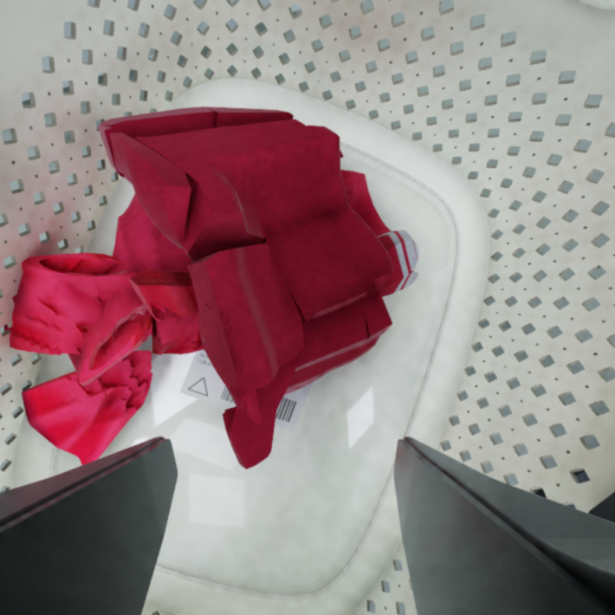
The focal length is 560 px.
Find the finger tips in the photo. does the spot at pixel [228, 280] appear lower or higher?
higher
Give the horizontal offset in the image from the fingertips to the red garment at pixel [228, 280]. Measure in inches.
left by 0.8 inches
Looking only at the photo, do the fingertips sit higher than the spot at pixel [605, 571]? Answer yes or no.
yes
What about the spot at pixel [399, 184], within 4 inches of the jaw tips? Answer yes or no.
no
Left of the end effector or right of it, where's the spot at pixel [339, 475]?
right
